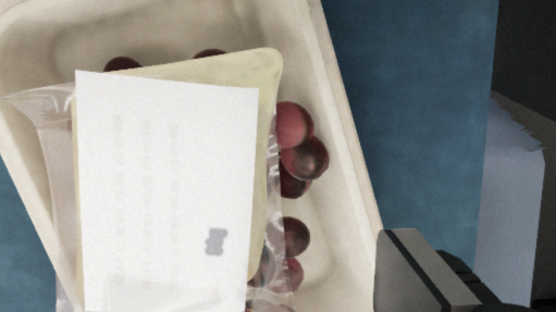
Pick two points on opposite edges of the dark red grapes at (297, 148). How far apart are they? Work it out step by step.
True span ≈ 1.7 cm
Endpoints: (280, 150), (326, 147)
Span in pixels = √((326 − 280)² + (150 − 147)²) = 46 px
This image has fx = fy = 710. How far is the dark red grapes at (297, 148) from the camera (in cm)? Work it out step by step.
Depth = focal length × true span / span in pixels = 710 × 1.7 / 46 = 26.2 cm
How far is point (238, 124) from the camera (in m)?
0.22
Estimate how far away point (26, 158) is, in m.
0.26
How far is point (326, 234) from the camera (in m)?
0.32
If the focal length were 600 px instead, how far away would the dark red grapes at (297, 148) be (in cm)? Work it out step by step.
Depth = focal length × true span / span in pixels = 600 × 1.7 / 46 = 22.2 cm
